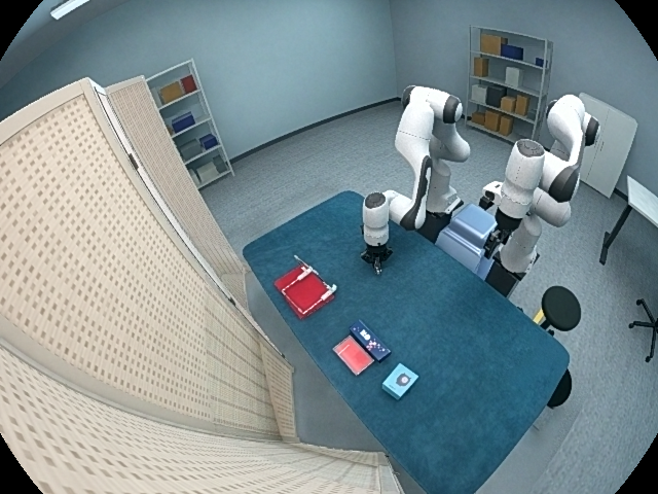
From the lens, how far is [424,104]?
688mm

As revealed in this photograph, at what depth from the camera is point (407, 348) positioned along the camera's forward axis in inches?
31.99

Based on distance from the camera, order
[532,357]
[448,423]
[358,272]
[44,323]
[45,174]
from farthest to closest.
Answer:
[358,272], [532,357], [448,423], [45,174], [44,323]

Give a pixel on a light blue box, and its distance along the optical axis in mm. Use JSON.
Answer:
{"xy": [400, 373], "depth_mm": 696}

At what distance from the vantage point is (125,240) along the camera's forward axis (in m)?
0.45

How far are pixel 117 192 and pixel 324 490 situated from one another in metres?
0.69

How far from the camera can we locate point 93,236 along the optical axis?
0.35 m

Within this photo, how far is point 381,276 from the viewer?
1.04m

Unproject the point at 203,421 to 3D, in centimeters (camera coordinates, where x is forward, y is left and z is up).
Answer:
(52.7, 33.4, -46.3)

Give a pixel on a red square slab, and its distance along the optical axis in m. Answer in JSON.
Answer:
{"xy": [311, 284], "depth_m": 1.053}

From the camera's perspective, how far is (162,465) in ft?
0.54

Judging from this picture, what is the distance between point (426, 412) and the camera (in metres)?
0.65

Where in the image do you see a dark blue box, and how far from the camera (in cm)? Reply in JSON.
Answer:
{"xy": [379, 347], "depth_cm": 79.8}

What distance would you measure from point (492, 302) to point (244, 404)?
101.1 centimetres

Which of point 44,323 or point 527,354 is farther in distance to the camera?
point 527,354

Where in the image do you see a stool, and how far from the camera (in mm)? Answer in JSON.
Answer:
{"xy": [564, 319], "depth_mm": 877}

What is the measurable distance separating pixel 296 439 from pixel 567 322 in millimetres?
1554

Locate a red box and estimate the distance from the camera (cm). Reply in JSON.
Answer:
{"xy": [351, 356], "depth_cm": 81.4}

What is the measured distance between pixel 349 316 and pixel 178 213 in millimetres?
951

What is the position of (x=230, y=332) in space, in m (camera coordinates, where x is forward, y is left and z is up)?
(0.863, 0.356, -0.311)

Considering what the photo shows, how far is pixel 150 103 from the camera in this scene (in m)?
1.00

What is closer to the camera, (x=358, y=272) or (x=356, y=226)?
(x=358, y=272)
